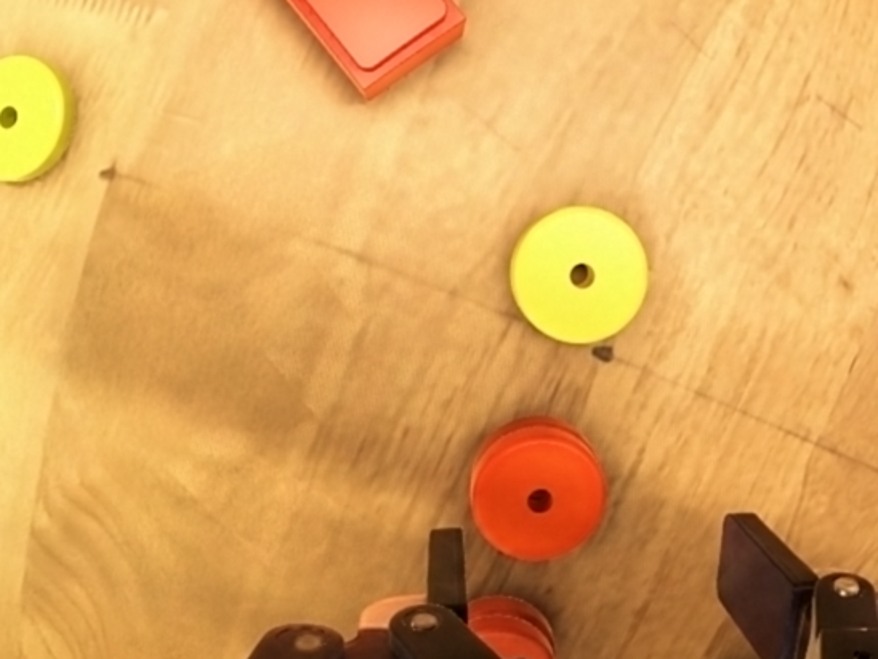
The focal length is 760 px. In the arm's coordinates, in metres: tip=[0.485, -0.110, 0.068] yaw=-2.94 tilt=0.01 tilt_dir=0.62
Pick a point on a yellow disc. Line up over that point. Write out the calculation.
Yellow disc: at (5, 146)
Spot straight below the gripper: (564, 495)
Offset right in the picture ≈ -0.156 m
Offset up in the picture ≈ 0.103 m
Picture right, in the arm's axes = (cos(yaw), sin(yaw)) = (cos(-2.94), sin(-2.94)) = (-0.980, -0.200)
Picture up, in the arm's axes = (-sin(yaw), cos(yaw)) = (0.200, -0.980)
Move = offset right × picture right + offset up × picture up = -0.156 × (-0.980, -0.200) + 0.103 × (0.200, -0.980) = (0.173, -0.070) m
New position = tip + move = (0.485, -0.110) + (0.173, -0.070) = (0.658, -0.180) m
Distance to move = √(0.173² + (-0.070)²) = 0.187 m
Already lined up (within 0.02 m)? 0.187 ≥ 0.02, so no
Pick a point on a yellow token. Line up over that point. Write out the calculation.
Yellow token: at (555, 255)
Spot straight below the gripper: (564, 495)
Offset right in the picture ≈ -0.002 m
Offset up in the picture ≈ 0.064 m
Picture right, in the arm's axes = (cos(yaw), sin(yaw)) = (cos(-2.94), sin(-2.94)) = (-0.980, -0.200)
Picture up, in the arm's axes = (-sin(yaw), cos(yaw)) = (0.200, -0.980)
Move = offset right × picture right + offset up × picture up = -0.002 × (-0.980, -0.200) + 0.064 × (0.200, -0.980) = (0.015, -0.062) m
New position = tip + move = (0.485, -0.110) + (0.015, -0.062) = (0.500, -0.172) m
Distance to move = √(0.015² + (-0.062)²) = 0.064 m
Already lined up (within 0.02 m)? 0.064 ≥ 0.02, so no
